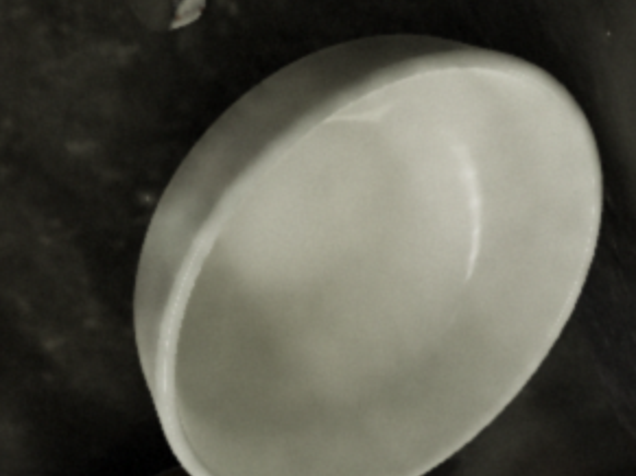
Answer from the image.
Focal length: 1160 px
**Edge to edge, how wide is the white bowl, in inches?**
5 inches or so.

